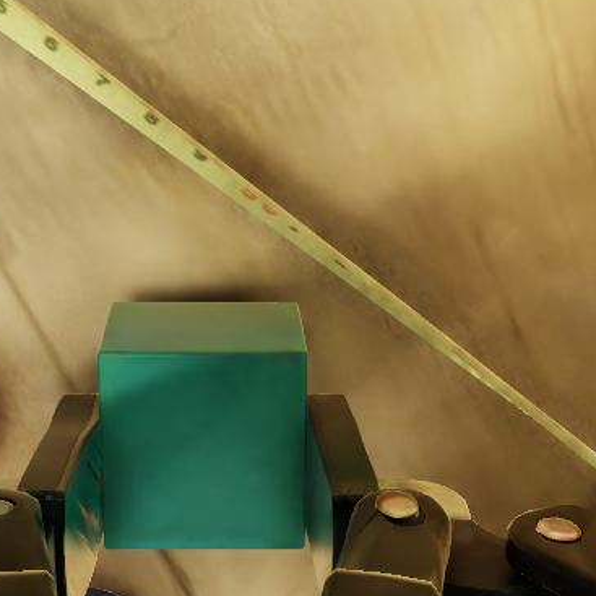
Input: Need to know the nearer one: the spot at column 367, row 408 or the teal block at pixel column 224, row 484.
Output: teal block at pixel column 224, row 484
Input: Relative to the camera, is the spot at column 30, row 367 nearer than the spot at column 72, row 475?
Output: no
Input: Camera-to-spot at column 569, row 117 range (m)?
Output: 0.192
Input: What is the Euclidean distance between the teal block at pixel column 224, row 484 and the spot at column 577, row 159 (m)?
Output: 0.081
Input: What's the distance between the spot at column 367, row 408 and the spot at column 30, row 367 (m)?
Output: 0.062
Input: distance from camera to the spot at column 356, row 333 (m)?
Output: 0.203
